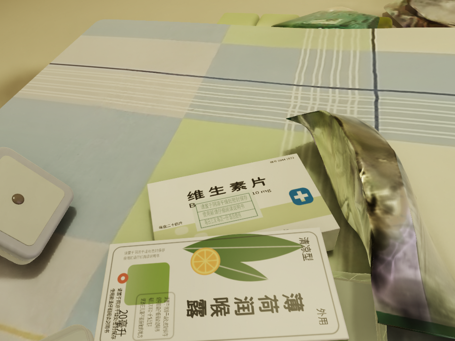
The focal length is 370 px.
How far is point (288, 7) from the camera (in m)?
1.147
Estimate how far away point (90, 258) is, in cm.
25.5
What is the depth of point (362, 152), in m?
0.211
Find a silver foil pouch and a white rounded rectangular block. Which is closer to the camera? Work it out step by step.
Silver foil pouch: at (404, 269), depth ≈ 17.6 cm
White rounded rectangular block: at (0, 188), depth ≈ 24.2 cm
Compare the depths: 17.6 < 24.2
Answer: silver foil pouch
